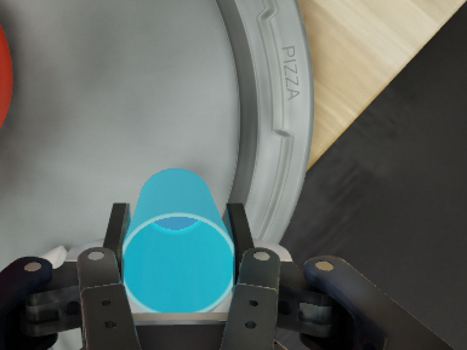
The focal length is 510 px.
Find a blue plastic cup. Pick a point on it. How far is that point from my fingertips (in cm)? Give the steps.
Where the fingertips would meet: pixel (177, 224), depth ≈ 20.9 cm
Blue plastic cup: pixel (174, 269), depth ≈ 20.5 cm
Forward = object depth - fingertip depth = 20.5 - 20.9 = -0.4 cm
Right of the fingertips ≈ -0.1 cm
Down from the fingertips ≈ 1.7 cm
Total distance = √(forward² + right² + down²) = √((-0.4)² + (-0.1)² + 1.7²) = 1.7 cm
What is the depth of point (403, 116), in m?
1.01
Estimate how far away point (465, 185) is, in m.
1.05
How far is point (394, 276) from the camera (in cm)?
110.7
